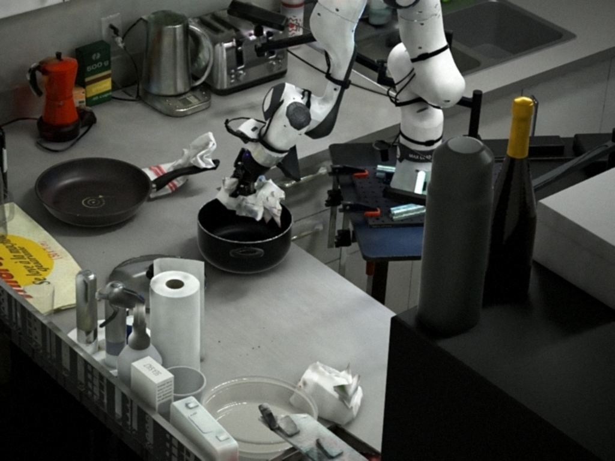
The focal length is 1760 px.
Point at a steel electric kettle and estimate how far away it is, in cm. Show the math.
Location: (160, 35)
Endpoints: (176, 11), (178, 94)
Span in pixels = √((178 - 176)² + (94 - 11)²) = 83 px
Physical span ≈ 24.5 cm
Depth = focal length × physical span / span in pixels = 1760 × 24.5 / 83 = 519.5 cm
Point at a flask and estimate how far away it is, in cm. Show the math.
Location: (455, 269)
Endpoints: (423, 231), (488, 237)
Span in pixels = √((488 - 423)² + (237 - 231)²) = 65 px
Physical span ≈ 10.7 cm
Depth = focal length × physical span / span in pixels = 1760 × 10.7 / 65 = 289.7 cm
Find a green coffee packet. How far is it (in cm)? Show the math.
Location: (93, 76)
Endpoints: (92, 42), (96, 105)
Span in pixels = √((96 - 92)² + (105 - 42)²) = 63 px
Physical span ≈ 19.0 cm
Depth = focal length × physical span / span in pixels = 1760 × 19.0 / 63 = 530.8 cm
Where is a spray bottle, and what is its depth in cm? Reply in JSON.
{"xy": [137, 347], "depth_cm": 389.2}
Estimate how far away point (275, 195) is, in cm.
451.5
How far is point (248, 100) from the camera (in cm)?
529.6
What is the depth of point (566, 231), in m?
3.049
